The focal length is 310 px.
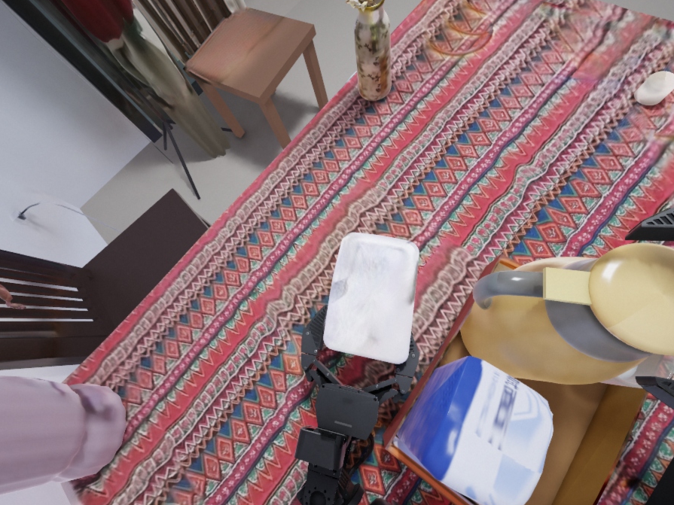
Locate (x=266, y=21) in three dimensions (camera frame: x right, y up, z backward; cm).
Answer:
(-29.5, 94.7, -126.9)

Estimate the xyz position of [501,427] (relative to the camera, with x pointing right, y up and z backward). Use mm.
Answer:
(139, -149, -274)

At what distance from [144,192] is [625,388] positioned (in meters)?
1.956

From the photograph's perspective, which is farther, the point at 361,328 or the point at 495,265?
the point at 495,265

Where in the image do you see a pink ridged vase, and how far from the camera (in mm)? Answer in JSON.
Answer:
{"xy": [14, 424], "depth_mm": 361}

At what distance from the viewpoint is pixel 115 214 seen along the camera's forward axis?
5.371 feet

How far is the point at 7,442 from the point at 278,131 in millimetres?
1256

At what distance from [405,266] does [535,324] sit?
0.174 m

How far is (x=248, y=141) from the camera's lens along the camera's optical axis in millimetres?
1658

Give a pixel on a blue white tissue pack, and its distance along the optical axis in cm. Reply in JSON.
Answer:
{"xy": [474, 427], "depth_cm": 27.1}

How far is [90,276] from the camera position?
0.965m

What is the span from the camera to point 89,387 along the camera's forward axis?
516 mm

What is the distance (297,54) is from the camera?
1213 millimetres

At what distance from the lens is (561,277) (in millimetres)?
244

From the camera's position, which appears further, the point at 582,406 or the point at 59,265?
the point at 59,265

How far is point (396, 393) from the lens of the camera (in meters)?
0.415

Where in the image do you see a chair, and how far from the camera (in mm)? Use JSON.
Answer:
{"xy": [247, 63], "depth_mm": 1208}

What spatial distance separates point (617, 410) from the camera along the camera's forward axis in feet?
1.383

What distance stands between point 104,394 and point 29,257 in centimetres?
59.0

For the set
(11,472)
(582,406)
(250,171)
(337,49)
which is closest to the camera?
(11,472)
